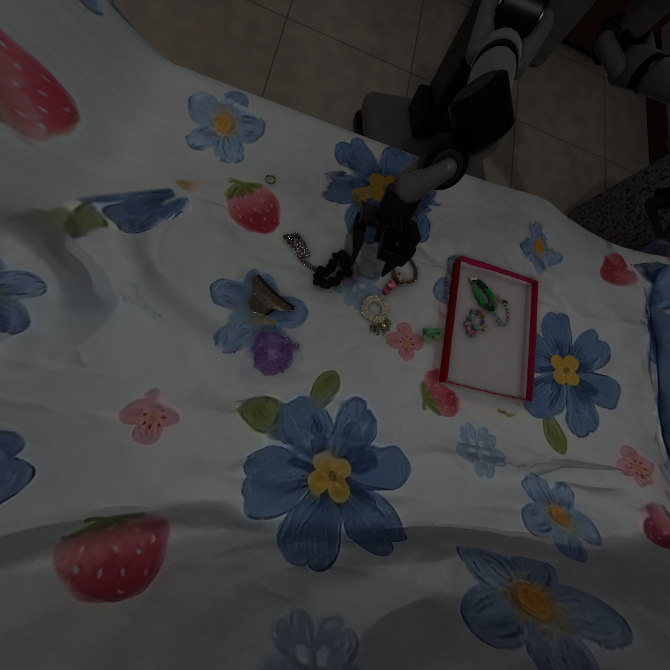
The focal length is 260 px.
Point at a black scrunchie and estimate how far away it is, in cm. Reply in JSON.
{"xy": [321, 281], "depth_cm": 52.3}
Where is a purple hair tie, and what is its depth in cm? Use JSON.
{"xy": [271, 348], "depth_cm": 48.2}
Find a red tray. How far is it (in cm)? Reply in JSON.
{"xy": [496, 353], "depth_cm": 61.4}
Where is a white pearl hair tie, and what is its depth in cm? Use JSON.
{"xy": [370, 299], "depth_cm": 55.2}
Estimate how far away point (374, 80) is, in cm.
121.2
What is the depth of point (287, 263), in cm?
53.7
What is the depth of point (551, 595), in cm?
33.5
